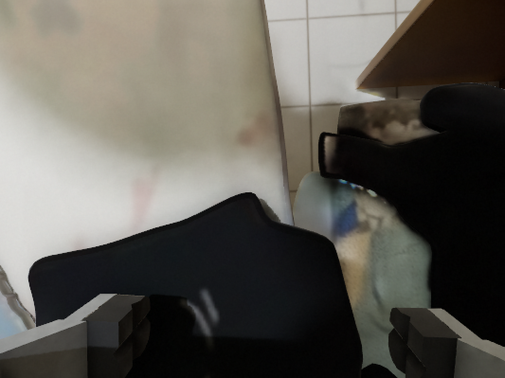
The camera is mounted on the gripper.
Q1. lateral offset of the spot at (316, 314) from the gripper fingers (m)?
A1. Right by 0.018 metres

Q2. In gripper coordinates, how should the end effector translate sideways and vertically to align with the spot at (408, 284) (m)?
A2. Right by 0.099 metres, down by 0.031 metres

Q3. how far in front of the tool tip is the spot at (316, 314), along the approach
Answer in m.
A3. 0.008 metres

